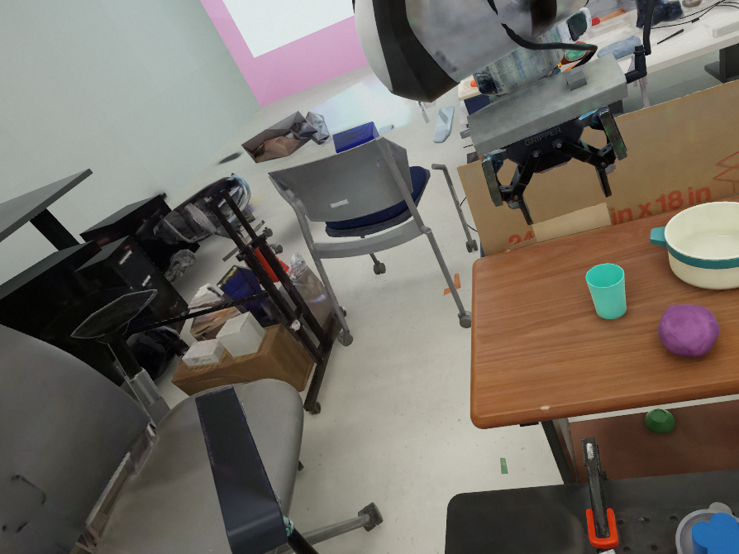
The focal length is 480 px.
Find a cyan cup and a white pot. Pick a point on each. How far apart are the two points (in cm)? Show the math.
Cyan cup: pixel (606, 298), depth ≈ 63.2 cm
White pot: pixel (722, 231), depth ≈ 69.5 cm
Offset across the image ≈ 21.3 cm
Depth offset = 69.5 - 63.2 = 6.3 cm
Straight-line distance = sqrt(offset across the image^2 + depth offset^2) = sqrt(21.3^2 + 6.3^2) = 22.2 cm
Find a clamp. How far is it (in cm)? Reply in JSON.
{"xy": [603, 538], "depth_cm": 47.7}
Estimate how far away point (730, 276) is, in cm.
60.8
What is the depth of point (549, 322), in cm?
69.6
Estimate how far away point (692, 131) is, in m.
0.752
